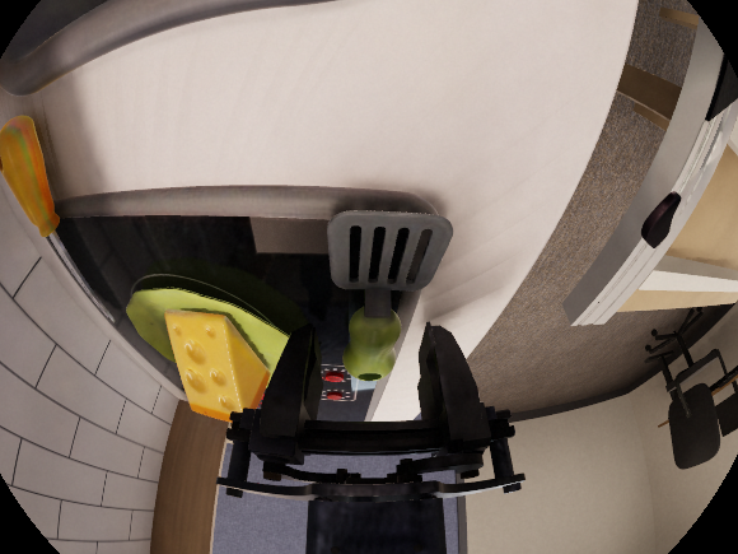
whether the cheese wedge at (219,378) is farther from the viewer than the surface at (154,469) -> no
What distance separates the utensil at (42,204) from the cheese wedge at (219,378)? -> 113 millimeters
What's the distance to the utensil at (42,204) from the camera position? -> 58 millimeters
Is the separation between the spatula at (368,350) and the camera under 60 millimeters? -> no
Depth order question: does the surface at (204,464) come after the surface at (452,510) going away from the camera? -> no
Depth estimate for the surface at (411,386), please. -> 192 millimeters
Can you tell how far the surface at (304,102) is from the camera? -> 59 millimeters
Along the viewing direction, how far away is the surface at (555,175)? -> 71 millimeters
